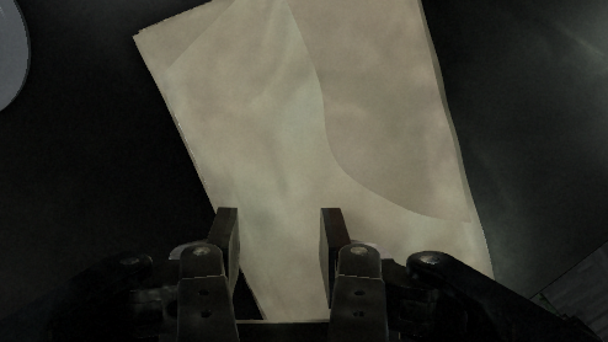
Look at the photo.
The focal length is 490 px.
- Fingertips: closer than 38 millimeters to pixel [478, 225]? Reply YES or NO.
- NO
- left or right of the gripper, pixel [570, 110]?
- Right.
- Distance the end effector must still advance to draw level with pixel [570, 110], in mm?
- Approx. 33 millimeters.
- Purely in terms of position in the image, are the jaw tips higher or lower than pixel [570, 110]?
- Lower.
